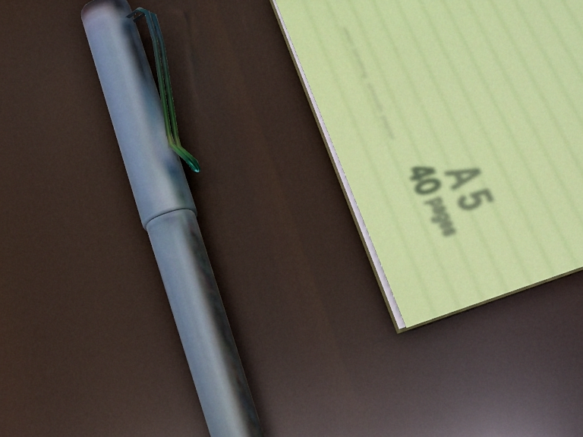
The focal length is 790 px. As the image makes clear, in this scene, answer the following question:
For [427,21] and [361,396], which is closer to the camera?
[361,396]

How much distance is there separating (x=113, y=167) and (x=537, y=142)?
0.107 m

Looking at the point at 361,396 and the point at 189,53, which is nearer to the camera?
the point at 361,396

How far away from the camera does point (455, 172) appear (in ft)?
0.624

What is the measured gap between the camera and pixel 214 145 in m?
0.204

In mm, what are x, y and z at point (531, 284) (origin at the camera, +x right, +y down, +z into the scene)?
(54, 15, 179)

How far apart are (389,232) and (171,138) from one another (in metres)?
0.057

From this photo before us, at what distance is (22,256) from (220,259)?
0.050 meters

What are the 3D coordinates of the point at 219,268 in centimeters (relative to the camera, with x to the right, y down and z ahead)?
(-1.8, 1.2, 19.2)

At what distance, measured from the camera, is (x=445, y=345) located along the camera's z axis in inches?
7.19

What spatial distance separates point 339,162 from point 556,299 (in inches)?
2.37

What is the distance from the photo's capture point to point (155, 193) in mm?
185

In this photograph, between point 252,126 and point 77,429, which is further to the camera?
point 252,126

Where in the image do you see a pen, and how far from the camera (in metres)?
(194, 278), 0.178 metres

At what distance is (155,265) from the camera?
0.632ft

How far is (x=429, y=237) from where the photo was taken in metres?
0.184

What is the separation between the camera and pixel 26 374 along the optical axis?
0.184 m

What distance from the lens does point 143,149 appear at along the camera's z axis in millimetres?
189
